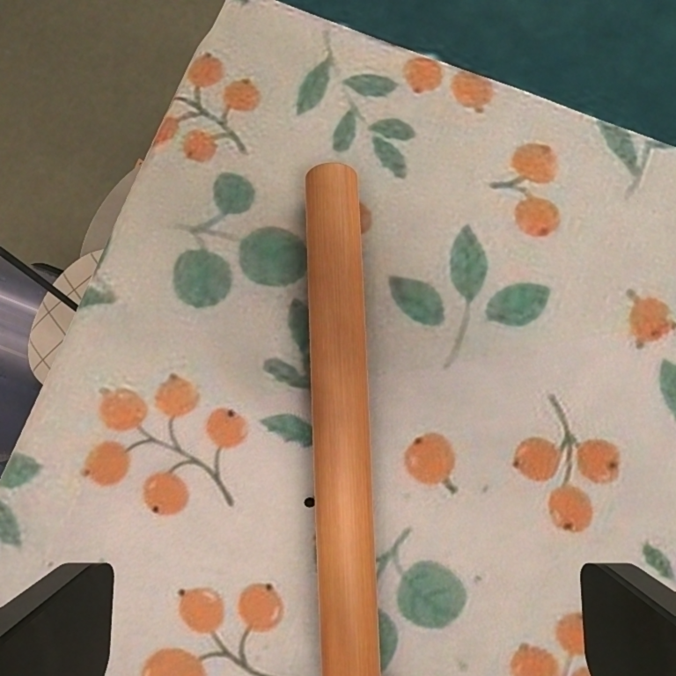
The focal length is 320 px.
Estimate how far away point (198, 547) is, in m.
0.156
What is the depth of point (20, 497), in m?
0.157
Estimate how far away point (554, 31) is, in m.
0.182
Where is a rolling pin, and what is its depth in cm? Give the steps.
Pixel: (329, 293)
Edges: (312, 421), (369, 418)
Size in pixels = sqrt((369 - 312)**2 + (421 - 418)**2) = 57 px
Real size ~ 2.5 cm
Depth = focal length * real size / size in pixels = 320 * 2.5 / 57 = 14.0 cm
